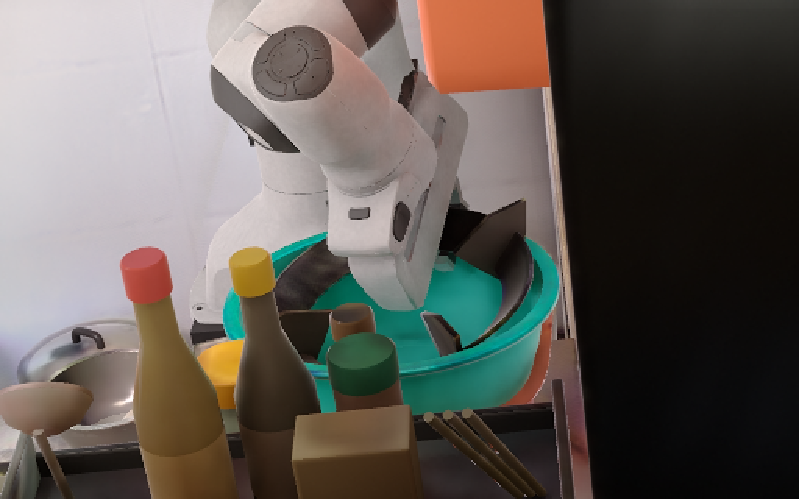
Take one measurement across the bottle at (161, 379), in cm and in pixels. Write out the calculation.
Actual size ≈ 4.7 cm
Endpoints: (134, 385), (204, 370)
Size in pixels = √((204 − 134)² + (385 − 370)²) = 72 px
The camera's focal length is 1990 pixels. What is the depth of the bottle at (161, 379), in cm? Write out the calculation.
Distance from the camera = focal length × actual size ÷ size in pixels = 1990 × 4.7 ÷ 72 = 129.9 cm
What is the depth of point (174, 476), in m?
1.33
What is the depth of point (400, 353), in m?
1.80
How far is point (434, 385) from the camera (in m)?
1.60
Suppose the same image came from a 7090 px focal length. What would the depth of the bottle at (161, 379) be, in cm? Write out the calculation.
Distance from the camera = focal length × actual size ÷ size in pixels = 7090 × 4.7 ÷ 72 = 462.8 cm
